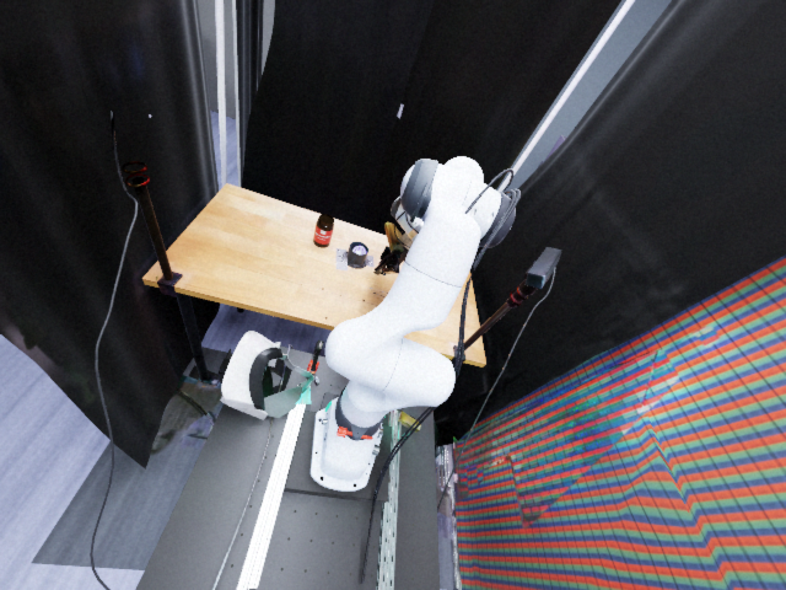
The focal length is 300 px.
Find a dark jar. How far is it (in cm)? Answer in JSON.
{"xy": [324, 232], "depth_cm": 118.3}
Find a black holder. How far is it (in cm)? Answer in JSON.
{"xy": [355, 263], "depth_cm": 123.8}
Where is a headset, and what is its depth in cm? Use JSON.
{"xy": [253, 363], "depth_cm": 70.3}
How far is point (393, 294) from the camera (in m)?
0.506
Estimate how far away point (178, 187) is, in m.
1.040
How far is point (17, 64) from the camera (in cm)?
48.5
